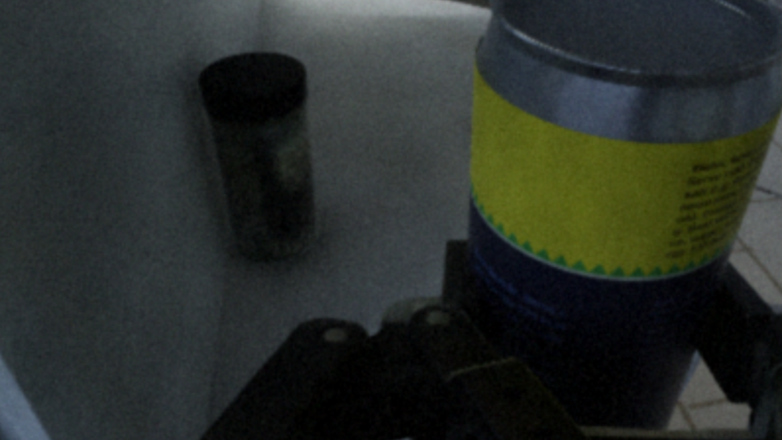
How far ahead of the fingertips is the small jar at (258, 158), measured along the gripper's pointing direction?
The small jar at (258, 158) is 11.3cm ahead.
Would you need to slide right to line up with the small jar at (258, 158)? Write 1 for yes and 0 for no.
0
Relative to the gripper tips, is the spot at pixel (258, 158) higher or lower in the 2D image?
In the 2D image, the spot at pixel (258, 158) appears higher than the gripper tips.
